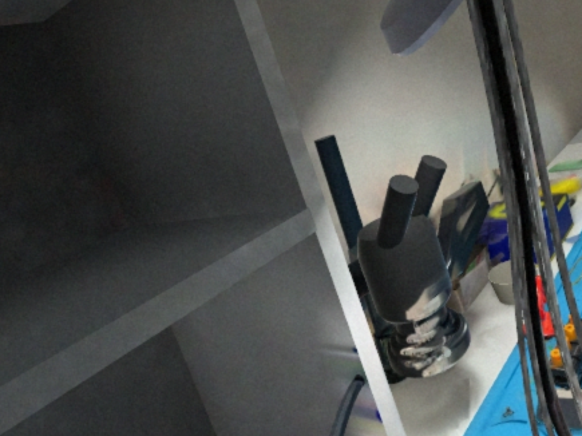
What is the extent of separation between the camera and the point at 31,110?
50.6 cm

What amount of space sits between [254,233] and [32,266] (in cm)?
25.2

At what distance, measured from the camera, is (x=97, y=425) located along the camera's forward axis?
54.0cm

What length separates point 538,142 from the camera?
199 mm

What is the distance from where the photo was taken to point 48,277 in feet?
1.456

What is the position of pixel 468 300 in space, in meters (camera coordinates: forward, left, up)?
(0.758, -0.285, -0.127)

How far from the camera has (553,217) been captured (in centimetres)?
20.9

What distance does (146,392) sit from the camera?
56.5 centimetres

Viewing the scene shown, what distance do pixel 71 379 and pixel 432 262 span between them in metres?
0.324

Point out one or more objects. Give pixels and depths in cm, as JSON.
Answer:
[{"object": "black microscope", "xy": [402, 273], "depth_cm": 48.6}]

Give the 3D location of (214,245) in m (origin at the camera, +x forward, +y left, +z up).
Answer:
(0.347, 0.039, -0.013)

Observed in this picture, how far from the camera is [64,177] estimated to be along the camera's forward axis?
52.2cm

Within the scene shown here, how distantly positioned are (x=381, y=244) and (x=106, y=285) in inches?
9.29

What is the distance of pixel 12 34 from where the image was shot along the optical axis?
1.628 feet
